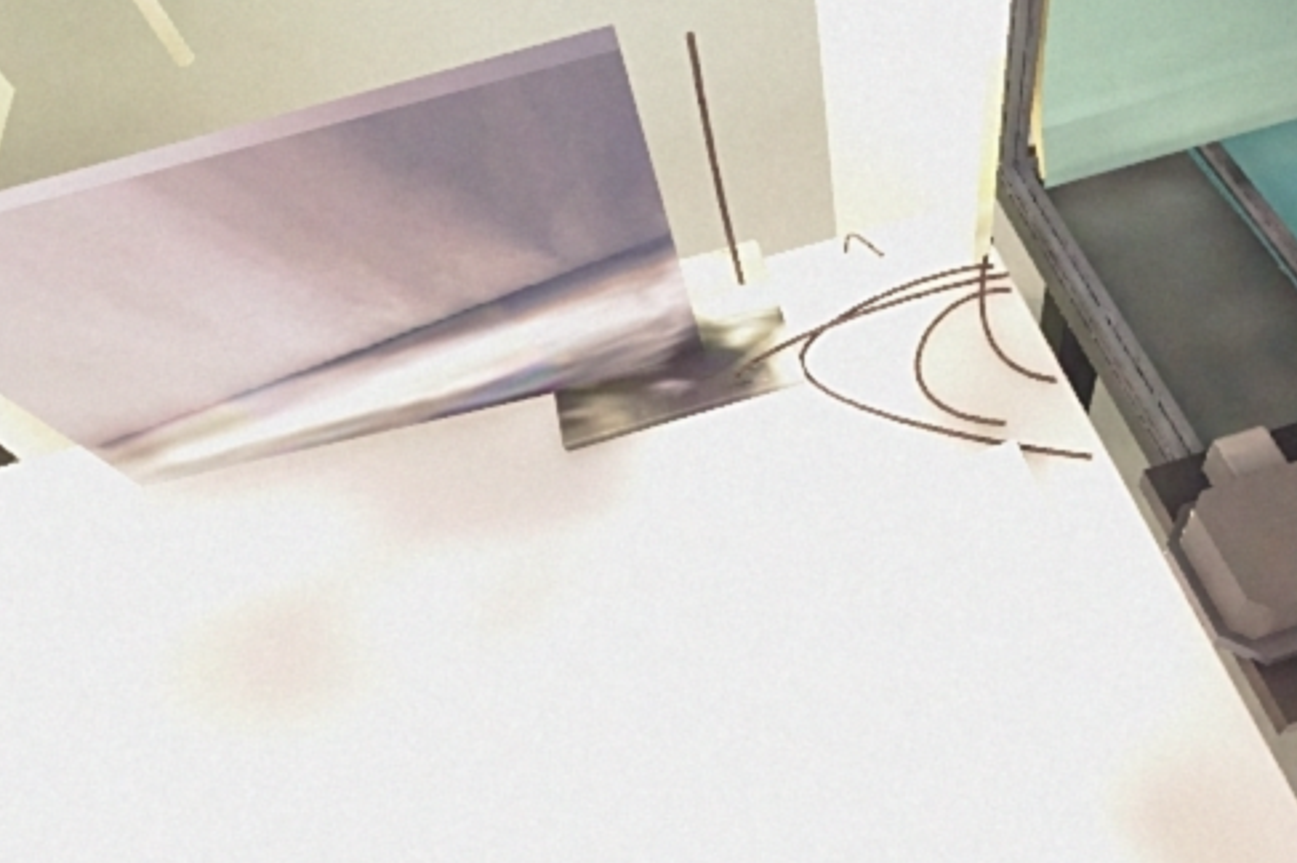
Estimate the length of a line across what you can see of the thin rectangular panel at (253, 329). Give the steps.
True size ≈ 45.2 cm
Opposite edges: (5, 397), (668, 216)
Size in the image = sqrt((668 - 5)^2 + (397 - 216)^2) = 687 px
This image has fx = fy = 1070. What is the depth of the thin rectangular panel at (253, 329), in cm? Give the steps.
Depth = focal length * true size / size in the image = 1070 * 45.2 / 687 = 70.4 cm
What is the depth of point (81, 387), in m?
0.713
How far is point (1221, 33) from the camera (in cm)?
87.6
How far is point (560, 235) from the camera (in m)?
0.704
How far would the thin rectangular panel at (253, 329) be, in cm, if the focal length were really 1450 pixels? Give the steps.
Depth = focal length * true size / size in the image = 1450 * 45.2 / 687 = 95.4 cm
